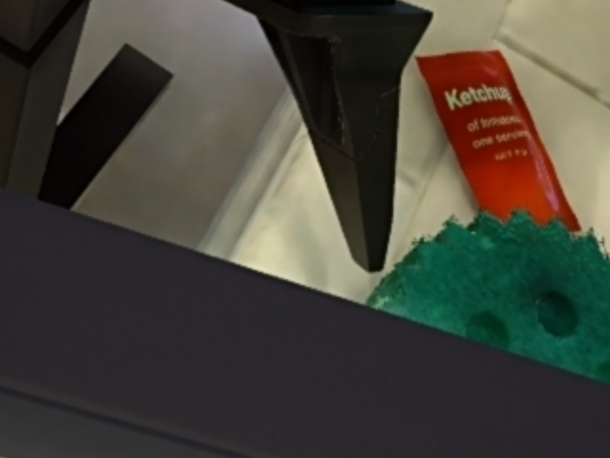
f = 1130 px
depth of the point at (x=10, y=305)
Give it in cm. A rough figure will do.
The point at (x=10, y=305) sits about 12 centimetres away.
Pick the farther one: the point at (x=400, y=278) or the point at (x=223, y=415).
The more distant is the point at (x=400, y=278).
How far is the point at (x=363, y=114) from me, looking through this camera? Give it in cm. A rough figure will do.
It's 26 centimetres away.
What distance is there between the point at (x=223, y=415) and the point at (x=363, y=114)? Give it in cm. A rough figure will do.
roughly 15 centimetres
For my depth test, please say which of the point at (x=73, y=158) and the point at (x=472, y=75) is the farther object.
The point at (x=73, y=158), it's more distant.
